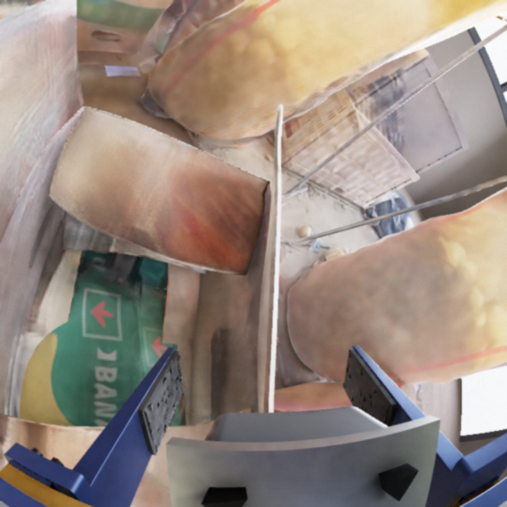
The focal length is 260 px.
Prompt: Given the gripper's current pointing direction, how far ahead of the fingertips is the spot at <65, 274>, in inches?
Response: 7.0 inches or so.

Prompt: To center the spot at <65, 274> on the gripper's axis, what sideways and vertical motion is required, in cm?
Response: Go 27.1 centimetres to the left and 1.3 centimetres up.

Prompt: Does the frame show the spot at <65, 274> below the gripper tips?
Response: No.

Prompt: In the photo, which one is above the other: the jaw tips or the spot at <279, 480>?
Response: The jaw tips appear above the spot at <279, 480> in the photo.

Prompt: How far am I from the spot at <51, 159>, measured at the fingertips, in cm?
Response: 25.0 centimetres away.

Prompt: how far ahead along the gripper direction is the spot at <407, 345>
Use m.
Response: 0.201 metres forward.

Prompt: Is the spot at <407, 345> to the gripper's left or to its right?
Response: The answer is right.

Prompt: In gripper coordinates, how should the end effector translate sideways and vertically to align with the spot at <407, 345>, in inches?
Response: The in-plane displacement from the gripper axis to the spot at <407, 345> amounts to 9.1 inches to the right and 4.0 inches down.

